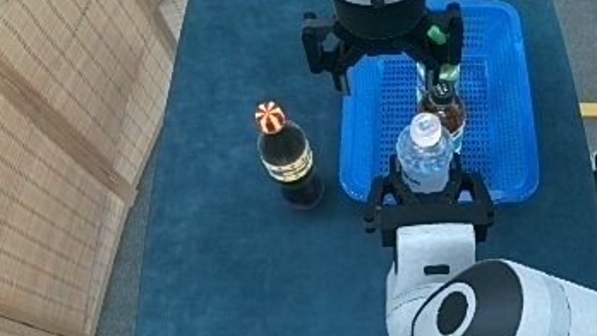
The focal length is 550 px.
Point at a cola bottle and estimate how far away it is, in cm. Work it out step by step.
Location: (292, 163)
Endpoints: (272, 175), (312, 157)
Size in pixels = sqrt((312 - 272)^2 + (175 - 157)^2) = 44 px
Actual size ≈ 5.7 cm
Depth = focal length * actual size / size in pixels = 550 * 5.7 / 44 = 71.2 cm
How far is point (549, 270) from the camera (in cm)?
74.8
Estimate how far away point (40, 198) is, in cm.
127.5
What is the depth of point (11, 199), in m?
1.166
